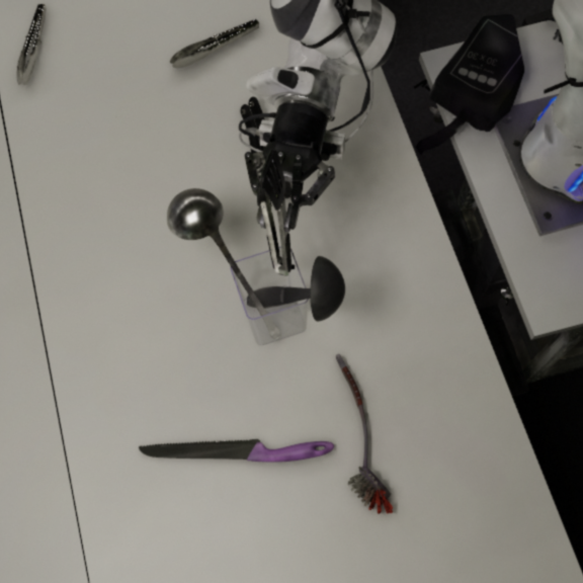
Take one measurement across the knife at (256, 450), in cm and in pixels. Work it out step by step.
Physical span ~ 31.7 cm
Opposite edges: (138, 447), (327, 452)
Span in the image = sqrt((327 - 138)**2 + (452 - 447)**2) = 189 px
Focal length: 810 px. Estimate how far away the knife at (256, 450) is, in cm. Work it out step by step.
Distance from the camera = focal length * physical span / span in the image = 810 * 31.7 / 189 = 135.9 cm
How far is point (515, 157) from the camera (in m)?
1.49
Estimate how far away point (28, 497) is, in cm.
134.9
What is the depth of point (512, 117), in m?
1.51
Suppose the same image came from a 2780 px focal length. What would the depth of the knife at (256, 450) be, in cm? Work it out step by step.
Distance from the camera = focal length * physical span / span in the image = 2780 * 31.7 / 189 = 466.3 cm
